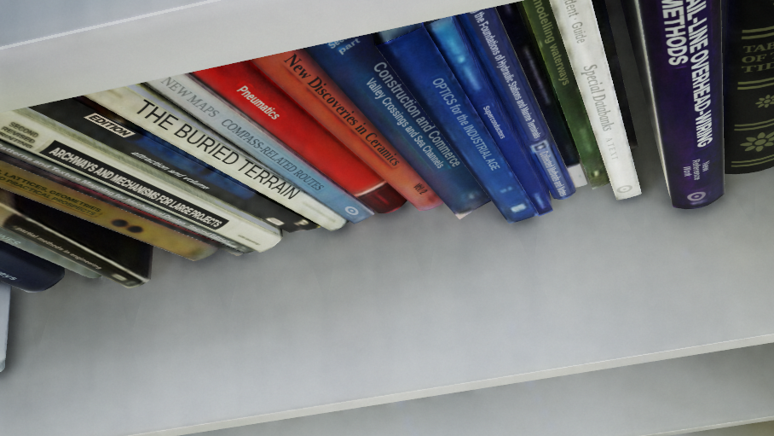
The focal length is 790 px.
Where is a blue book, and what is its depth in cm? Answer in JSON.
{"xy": [458, 115], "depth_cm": 44.6}
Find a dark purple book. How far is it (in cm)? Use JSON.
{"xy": [682, 124], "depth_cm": 45.7}
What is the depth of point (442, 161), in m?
0.53
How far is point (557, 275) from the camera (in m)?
0.57
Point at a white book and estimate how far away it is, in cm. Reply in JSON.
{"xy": [574, 2], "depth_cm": 37.6}
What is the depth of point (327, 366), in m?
0.57
